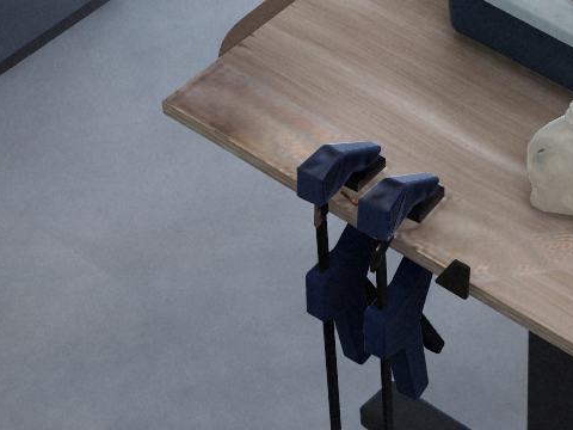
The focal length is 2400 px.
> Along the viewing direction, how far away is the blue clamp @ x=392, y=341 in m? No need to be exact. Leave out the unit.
1.7
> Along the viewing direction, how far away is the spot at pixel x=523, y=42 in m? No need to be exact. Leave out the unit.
1.7
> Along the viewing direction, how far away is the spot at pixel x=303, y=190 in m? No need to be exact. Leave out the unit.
1.6
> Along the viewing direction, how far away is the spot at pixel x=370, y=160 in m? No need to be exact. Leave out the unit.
1.7
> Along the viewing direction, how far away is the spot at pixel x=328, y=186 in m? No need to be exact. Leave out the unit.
1.6
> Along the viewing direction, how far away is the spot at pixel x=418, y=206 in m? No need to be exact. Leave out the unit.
1.6
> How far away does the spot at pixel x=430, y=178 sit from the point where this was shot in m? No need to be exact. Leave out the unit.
1.6
